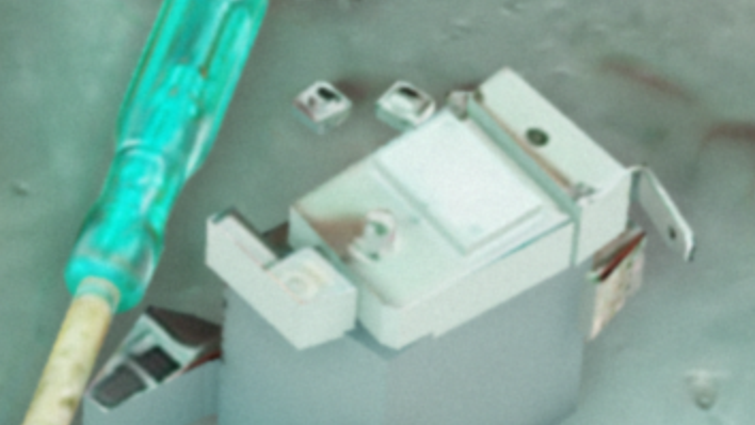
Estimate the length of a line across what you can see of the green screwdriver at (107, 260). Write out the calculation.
Actual size: about 1.7 cm
Opposite edges: (72, 246), (151, 278)
Size in pixels = sqrt((151 - 72)^2 + (278 - 246)^2) = 85 px
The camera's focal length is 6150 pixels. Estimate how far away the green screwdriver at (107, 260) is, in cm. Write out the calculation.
Depth = focal length * actual size / size in pixels = 6150 * 1.7 / 85 = 123.0 cm
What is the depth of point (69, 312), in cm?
122.3
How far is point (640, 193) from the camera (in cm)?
126.4
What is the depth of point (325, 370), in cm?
117.3
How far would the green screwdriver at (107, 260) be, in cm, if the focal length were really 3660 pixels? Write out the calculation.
Depth = focal length * actual size / size in pixels = 3660 * 1.7 / 85 = 73.2 cm
